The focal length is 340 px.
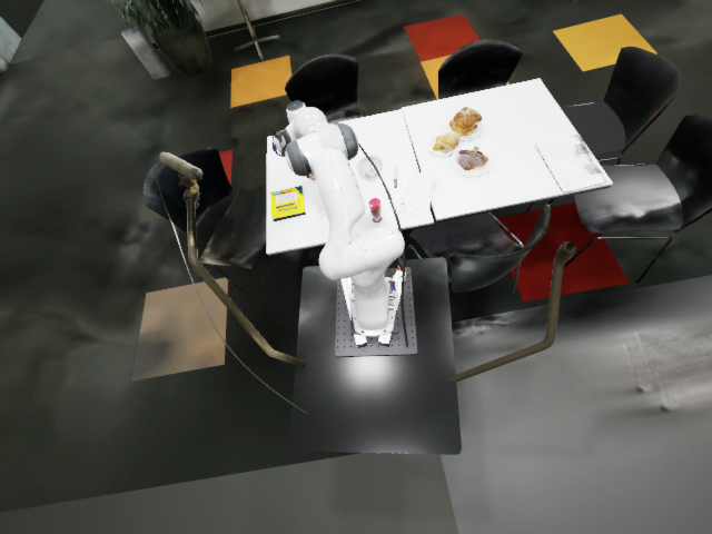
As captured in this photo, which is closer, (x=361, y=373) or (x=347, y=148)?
(x=347, y=148)

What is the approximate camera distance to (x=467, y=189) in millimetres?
1544

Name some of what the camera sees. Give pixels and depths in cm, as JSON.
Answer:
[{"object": "dark brown bread", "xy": [467, 157], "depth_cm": 158.7}, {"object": "white paper", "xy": [418, 186], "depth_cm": 158.5}]

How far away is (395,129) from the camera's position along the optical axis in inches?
70.13

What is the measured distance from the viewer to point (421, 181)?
1.594 metres

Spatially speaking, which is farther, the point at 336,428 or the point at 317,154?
the point at 336,428

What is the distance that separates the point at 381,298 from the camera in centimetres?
117.0

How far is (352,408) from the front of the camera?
1180 mm

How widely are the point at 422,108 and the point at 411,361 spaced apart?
1336 mm

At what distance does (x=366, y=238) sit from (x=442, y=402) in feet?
2.046

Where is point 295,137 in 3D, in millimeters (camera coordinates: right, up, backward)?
(-200, 427, -1124)

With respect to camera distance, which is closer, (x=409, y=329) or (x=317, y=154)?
(x=317, y=154)

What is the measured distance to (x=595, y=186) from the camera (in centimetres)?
145.7

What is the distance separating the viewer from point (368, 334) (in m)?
1.219

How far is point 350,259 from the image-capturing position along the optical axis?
0.947 m

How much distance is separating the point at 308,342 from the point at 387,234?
1.929ft

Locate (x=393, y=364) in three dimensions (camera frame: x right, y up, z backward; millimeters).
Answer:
(134, -350, -1229)

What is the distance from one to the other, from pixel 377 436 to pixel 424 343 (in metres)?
0.355
